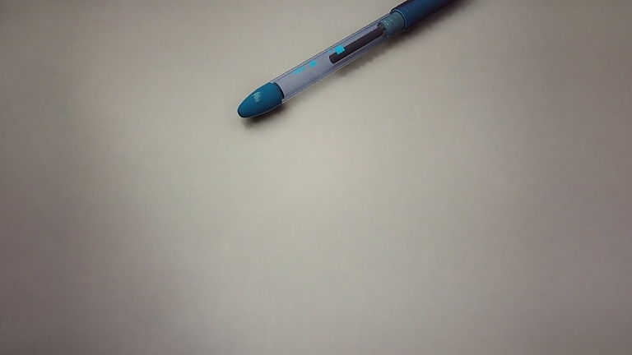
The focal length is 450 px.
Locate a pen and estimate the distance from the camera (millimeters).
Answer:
(267, 103), 182 millimeters

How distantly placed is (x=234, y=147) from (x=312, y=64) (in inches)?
1.89

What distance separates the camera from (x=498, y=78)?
18.2cm

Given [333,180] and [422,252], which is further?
[333,180]

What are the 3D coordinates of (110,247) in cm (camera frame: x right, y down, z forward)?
(-7.1, 2.4, 15.5)

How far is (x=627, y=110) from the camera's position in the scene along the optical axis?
0.525 feet

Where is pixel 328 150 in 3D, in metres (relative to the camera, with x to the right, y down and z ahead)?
(0.005, -0.010, 0.170)

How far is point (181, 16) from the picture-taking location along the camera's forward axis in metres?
0.259

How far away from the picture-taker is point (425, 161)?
15.9cm

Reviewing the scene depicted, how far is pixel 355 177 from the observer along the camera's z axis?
15.9cm

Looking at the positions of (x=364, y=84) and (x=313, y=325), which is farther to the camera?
(x=364, y=84)

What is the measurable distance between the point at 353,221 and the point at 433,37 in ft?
0.353

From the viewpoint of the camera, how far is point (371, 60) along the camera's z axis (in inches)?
7.98

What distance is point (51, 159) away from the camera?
19.2cm

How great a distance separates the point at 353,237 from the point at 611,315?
0.235ft

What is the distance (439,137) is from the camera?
0.165m

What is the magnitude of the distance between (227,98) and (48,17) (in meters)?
0.168

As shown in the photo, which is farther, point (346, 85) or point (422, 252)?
point (346, 85)
